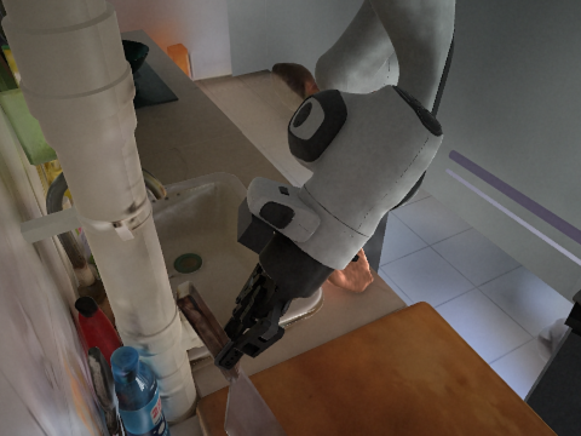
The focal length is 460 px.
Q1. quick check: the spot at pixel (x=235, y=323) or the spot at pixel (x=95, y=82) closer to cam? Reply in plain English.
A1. The spot at pixel (x=95, y=82) is nearer the lens.

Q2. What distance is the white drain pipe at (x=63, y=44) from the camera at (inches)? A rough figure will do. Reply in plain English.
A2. Looks like 14 inches.

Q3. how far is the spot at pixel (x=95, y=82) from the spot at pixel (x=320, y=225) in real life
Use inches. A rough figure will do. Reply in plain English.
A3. Looks like 9 inches.

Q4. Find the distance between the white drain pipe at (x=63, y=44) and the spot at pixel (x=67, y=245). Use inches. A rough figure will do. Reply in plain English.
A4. Close to 18 inches.

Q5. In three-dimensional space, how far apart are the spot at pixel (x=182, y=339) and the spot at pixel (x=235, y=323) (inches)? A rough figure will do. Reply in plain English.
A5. Just about 5 inches.

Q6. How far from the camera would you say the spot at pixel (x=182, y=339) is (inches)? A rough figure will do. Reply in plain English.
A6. Roughly 25 inches.

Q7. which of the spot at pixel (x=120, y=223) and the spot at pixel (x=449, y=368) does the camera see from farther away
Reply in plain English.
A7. The more distant is the spot at pixel (x=449, y=368).

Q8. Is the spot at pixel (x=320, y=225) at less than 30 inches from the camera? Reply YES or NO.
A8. YES

